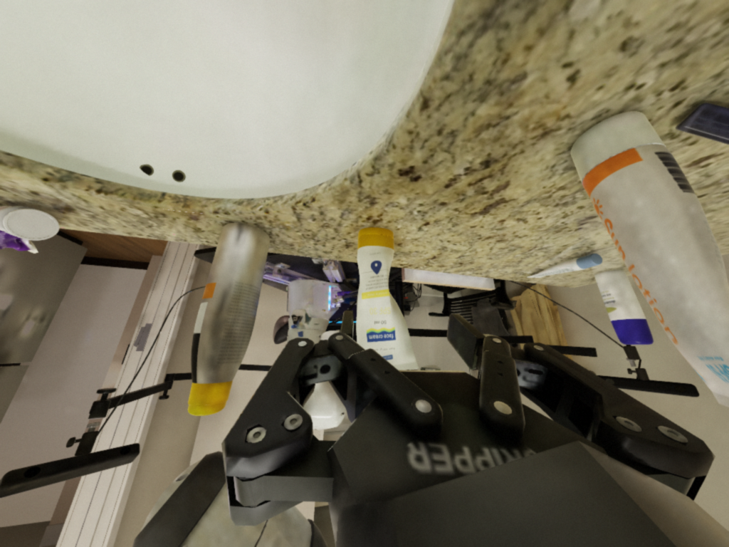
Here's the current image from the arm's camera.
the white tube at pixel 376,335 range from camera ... 21.9 centimetres
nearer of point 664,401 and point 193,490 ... point 193,490
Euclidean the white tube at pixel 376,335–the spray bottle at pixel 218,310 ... 15.9 centimetres
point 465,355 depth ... 13.5 centimetres
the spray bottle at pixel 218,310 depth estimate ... 20.8 centimetres
